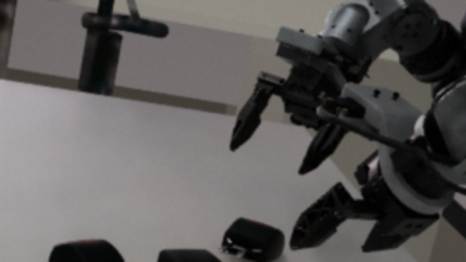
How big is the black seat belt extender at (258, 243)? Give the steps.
Real span: about 6.3 cm
Edges: (224, 232), (283, 251)
Span in pixels = sqrt((283 - 224)^2 + (251 - 232)^2) = 62 px
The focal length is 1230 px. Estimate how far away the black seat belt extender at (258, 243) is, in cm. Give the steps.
Distance from the camera = focal length * real span / span in pixels = 1230 * 6.3 / 62 = 125.0 cm
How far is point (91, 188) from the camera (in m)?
1.30
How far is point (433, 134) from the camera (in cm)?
86.7
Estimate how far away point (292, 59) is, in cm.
117.9
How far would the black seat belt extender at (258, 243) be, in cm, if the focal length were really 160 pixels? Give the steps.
Distance from the camera = focal length * real span / span in pixels = 160 * 6.3 / 62 = 16.3 cm
